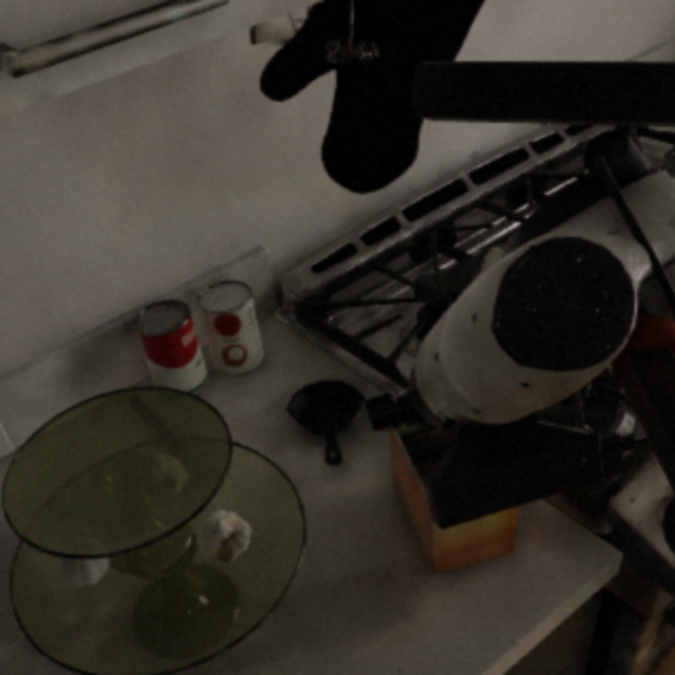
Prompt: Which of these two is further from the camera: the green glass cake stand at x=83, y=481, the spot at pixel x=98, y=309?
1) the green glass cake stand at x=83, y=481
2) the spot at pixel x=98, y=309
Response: 2

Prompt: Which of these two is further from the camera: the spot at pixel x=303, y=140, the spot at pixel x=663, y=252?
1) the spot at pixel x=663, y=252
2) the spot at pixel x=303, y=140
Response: 2

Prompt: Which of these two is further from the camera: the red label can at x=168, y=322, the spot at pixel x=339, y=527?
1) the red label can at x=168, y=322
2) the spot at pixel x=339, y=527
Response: 1

